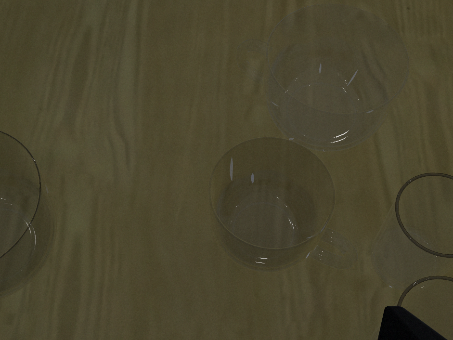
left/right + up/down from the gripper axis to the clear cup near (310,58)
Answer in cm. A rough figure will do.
right: 9, then down: 7
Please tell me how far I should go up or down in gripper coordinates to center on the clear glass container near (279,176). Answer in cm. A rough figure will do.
down: 13
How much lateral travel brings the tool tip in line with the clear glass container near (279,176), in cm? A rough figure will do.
right: 6
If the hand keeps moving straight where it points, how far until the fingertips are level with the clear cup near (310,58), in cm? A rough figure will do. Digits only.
38
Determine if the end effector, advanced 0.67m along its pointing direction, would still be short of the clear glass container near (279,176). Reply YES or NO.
NO.
